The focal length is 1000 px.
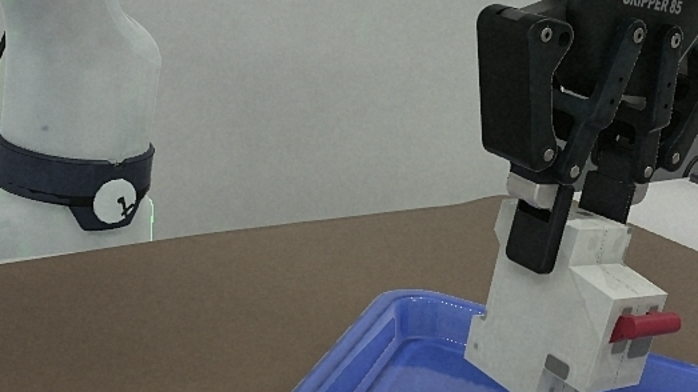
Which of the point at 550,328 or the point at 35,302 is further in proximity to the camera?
the point at 35,302

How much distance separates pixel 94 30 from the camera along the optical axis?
28.00 inches

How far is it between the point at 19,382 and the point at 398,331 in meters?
0.211

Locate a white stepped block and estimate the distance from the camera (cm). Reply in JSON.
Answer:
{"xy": [598, 331], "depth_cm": 37.7}

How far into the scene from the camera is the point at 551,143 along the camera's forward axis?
0.362 m

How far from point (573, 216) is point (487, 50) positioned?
90mm

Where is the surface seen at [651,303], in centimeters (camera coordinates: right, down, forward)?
(11.9, 4.2, 38.9)

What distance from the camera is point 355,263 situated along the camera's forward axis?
71.6 centimetres

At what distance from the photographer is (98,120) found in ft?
2.429

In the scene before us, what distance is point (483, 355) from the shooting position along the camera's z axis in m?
0.423

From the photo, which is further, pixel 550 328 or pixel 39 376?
pixel 39 376

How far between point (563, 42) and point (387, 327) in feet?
0.877

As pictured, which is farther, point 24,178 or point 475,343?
point 24,178

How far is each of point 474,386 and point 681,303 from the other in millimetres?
264

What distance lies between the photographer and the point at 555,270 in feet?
1.288

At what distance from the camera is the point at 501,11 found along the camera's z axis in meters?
0.351

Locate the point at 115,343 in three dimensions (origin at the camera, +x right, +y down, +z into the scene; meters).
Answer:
(-0.123, 0.078, 0.547)

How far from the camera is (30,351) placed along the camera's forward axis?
20.65 inches
